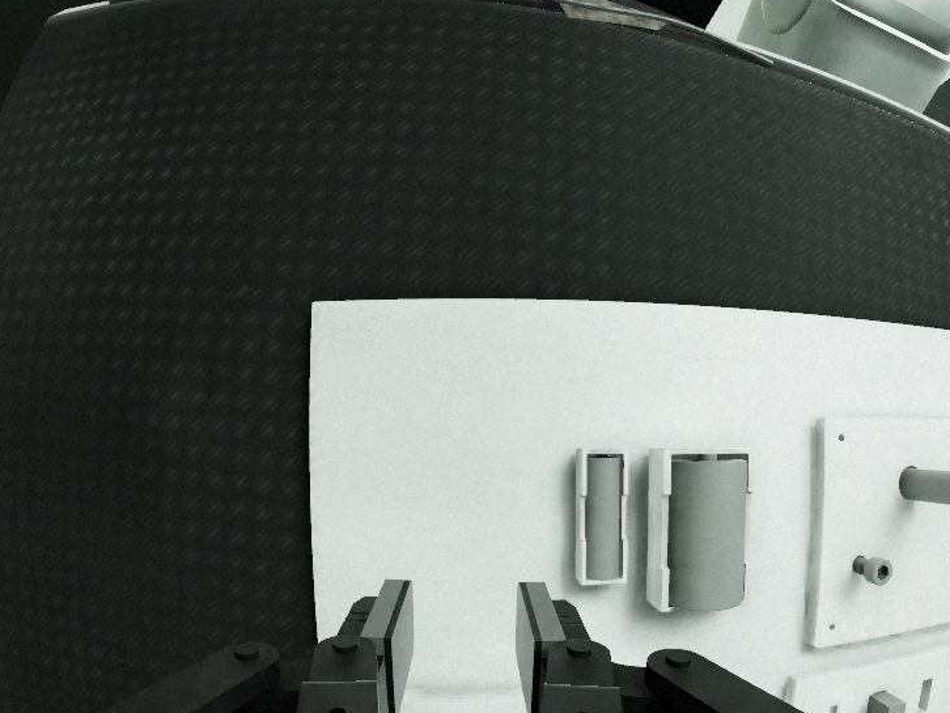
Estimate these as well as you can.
**Question:** With 200 mm more along my pointing direction, would I still be short of the gray thin rod at [602, 513]?
**Answer:** No

**Question:** Which way should the end effector shift to line up with the gray peg at [945, 483], left or right?
**Answer:** Right

**Question:** The gray thin rod at [602, 513]: left or right of the hand?
**Answer:** Right

**Question:** Is the gray thick cylinder at [715, 489] to the gripper's left or to its right?
**Answer:** Right

